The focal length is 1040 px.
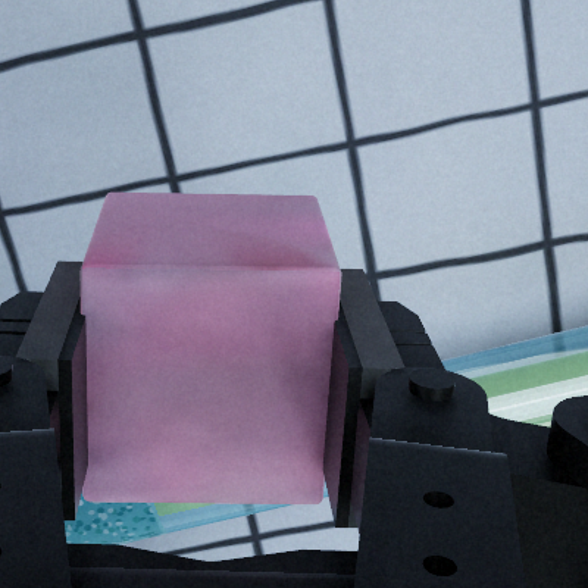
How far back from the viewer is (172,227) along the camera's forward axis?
145 mm

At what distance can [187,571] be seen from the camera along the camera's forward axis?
8.5 cm

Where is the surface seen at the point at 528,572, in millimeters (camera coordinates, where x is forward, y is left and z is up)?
(113, -25, -30)

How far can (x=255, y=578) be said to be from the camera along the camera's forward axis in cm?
8.4

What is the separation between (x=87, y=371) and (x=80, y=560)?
5.1 cm

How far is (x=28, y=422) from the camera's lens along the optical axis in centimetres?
10.3

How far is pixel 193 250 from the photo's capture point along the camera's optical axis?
13.6 cm

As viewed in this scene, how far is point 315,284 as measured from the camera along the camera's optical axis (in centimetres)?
13.2

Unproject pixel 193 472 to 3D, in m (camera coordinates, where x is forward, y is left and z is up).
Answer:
(0.141, 0.014, -0.024)

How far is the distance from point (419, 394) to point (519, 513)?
0.016 m

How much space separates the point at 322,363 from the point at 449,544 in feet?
0.190

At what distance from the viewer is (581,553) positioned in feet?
0.364

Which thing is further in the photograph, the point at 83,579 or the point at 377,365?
the point at 377,365

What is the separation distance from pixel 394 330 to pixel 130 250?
0.123ft

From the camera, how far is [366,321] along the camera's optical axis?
13.5cm

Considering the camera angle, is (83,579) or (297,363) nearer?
(83,579)

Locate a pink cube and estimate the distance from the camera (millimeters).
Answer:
(216, 353), 135 millimeters
